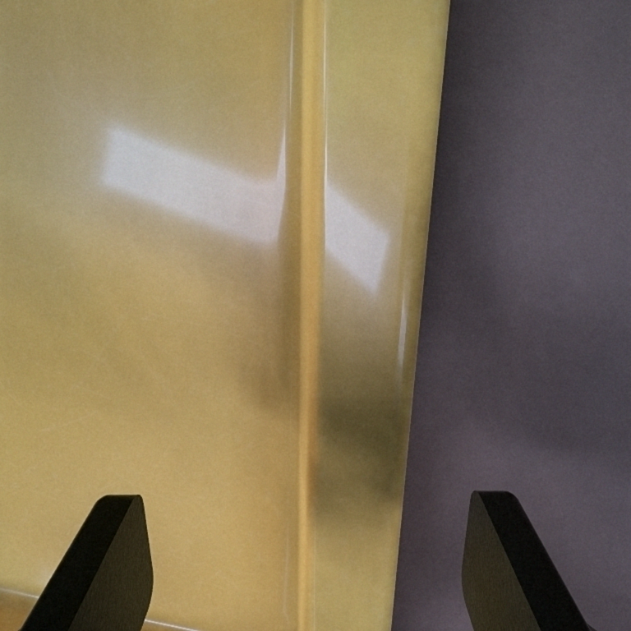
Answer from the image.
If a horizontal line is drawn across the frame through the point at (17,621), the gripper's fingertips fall above it.
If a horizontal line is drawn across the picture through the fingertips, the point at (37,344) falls above it.
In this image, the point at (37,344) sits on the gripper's left.
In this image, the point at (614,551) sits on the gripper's right.
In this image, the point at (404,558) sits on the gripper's right.
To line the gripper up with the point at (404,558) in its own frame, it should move 2.5 cm to the right and 4.4 cm down.
